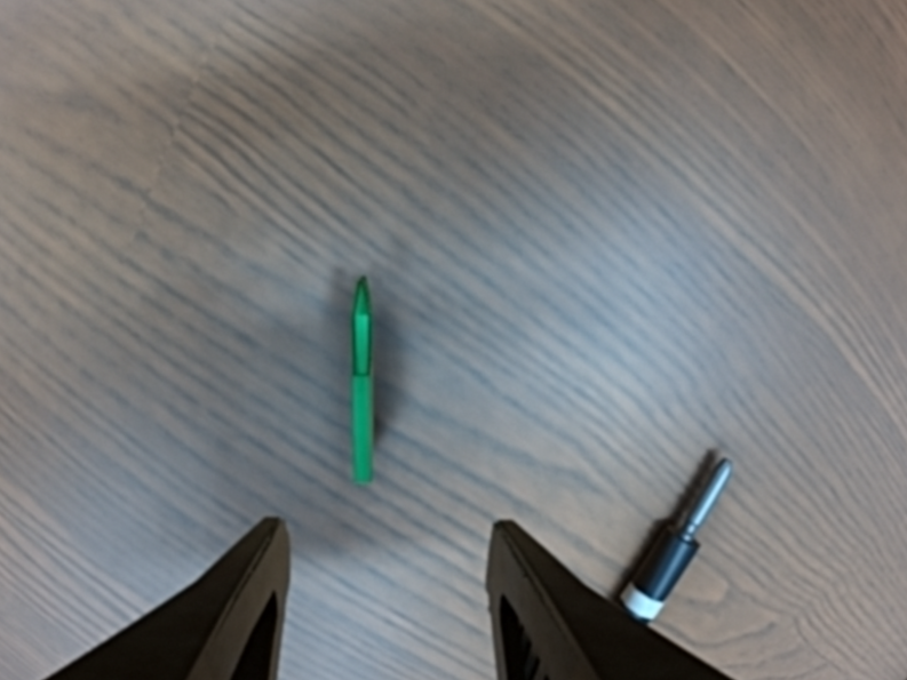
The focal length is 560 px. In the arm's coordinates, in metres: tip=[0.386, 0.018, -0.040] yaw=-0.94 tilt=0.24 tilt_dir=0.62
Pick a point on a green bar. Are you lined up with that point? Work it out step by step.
Green bar: at (366, 410)
Spot straight below the gripper: (386, 437)
Error right in the image ≈ -0.005 m
Error up in the image ≈ 0.014 m
Image right, in the arm's axes = (cos(yaw), sin(yaw)) = (cos(-0.94), sin(-0.94)) = (0.590, -0.808)
Image up, in the arm's axes = (-sin(yaw), cos(yaw)) = (0.808, 0.590)
Move = error right * image right + error up * image up = -0.005 * (0.590, -0.808) + 0.014 * (0.808, 0.590) = (0.008, 0.012) m
Target = tip + move = (0.386, 0.018) + (0.008, 0.012) = (0.394, 0.030) m
Distance to move = sqrt(0.008^2 + 0.012^2) = 0.014 m
Lined up (within 0.02 m)? 0.014 < 0.02, so yes
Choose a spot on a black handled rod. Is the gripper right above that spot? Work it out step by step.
Black handled rod: at (642, 596)
Spot straight below the gripper: (386, 437)
Error right in the image ≈ 0.079 m
Error up in the image ≈ -0.050 m
Image right, in the arm's axes = (cos(yaw), sin(yaw)) = (cos(-0.94), sin(-0.94)) = (0.590, -0.808)
Image up, in the arm's axes = (-sin(yaw), cos(yaw)) = (0.808, 0.590)
Move = error right * image right + error up * image up = 0.079 * (0.590, -0.808) + (-0.050) * (0.808, 0.590) = (0.006, -0.093) m
Target = tip + move = (0.386, 0.018) + (0.006, -0.093) = (0.392, -0.075) m
Distance to move = sqrt(0.006^2 + (-0.093)^2) = 0.093 m
Lined up (within 0.02 m)? 0.093 >= 0.02, so no
